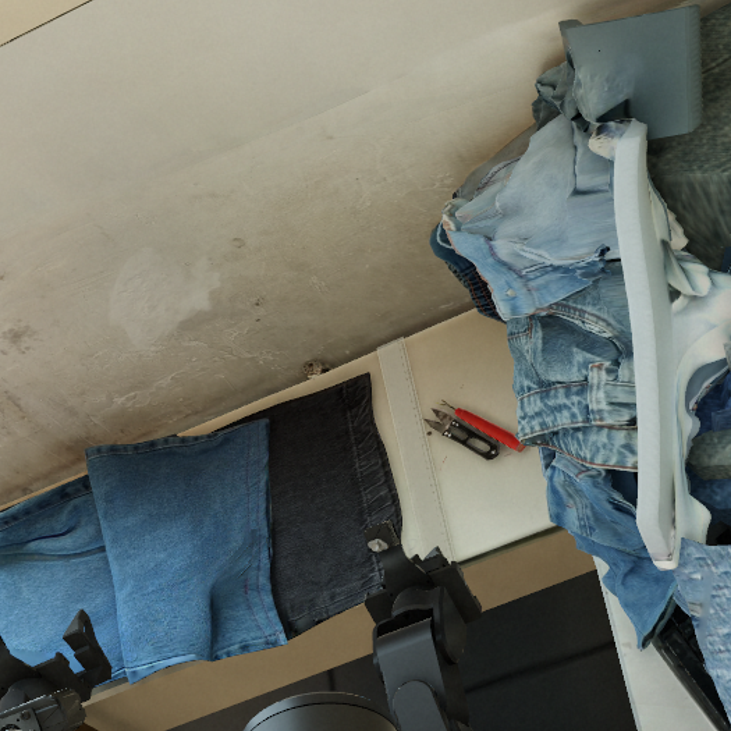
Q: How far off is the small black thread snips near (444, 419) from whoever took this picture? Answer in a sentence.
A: In this image, the depth of the small black thread snips near (444, 419) is roughly 2.08 meters.
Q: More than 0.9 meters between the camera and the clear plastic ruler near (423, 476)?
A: Yes.
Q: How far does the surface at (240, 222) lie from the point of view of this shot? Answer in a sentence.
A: The surface at (240, 222) is at a depth of 1.97 meters.
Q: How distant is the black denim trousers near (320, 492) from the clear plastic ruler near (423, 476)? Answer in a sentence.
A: Measured in 3D, the distance from the clear plastic ruler near (423, 476) to the black denim trousers near (320, 492) is 0.12 meters.
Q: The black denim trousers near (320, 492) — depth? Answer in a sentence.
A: The distance between the lens and the black denim trousers near (320, 492) is 2.10 meters.
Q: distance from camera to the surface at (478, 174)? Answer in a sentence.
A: Looking through the camera, the surface at (478, 174) is about 1.95 meters away.
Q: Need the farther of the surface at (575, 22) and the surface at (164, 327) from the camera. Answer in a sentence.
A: Of the surface at (575, 22) and the surface at (164, 327), the more distant from the viewpoint is the surface at (164, 327).
